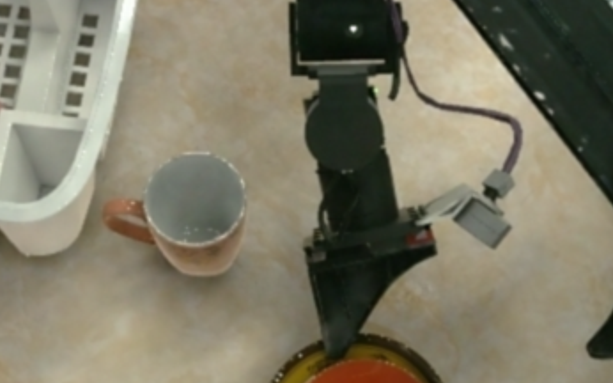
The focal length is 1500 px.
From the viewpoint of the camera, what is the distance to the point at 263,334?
126.9cm

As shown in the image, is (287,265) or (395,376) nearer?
(395,376)

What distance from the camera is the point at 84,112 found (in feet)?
4.408

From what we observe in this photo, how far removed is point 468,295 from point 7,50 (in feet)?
1.529

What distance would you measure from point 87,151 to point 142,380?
205 millimetres

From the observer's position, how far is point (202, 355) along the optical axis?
1.262 metres

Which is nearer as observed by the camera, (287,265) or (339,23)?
(339,23)

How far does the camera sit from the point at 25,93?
4.330ft

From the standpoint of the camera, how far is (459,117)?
135.7cm

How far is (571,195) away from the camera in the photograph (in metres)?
1.323

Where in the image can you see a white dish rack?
(46,171)

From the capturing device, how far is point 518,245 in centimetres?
130.3

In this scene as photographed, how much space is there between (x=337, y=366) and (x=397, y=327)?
110 mm

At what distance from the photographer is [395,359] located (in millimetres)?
1185

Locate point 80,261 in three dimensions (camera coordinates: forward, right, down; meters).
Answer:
(1.299, -0.193, 0.060)

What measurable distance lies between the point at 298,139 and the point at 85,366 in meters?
0.276

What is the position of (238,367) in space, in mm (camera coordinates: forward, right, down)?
(1257, -57, 148)
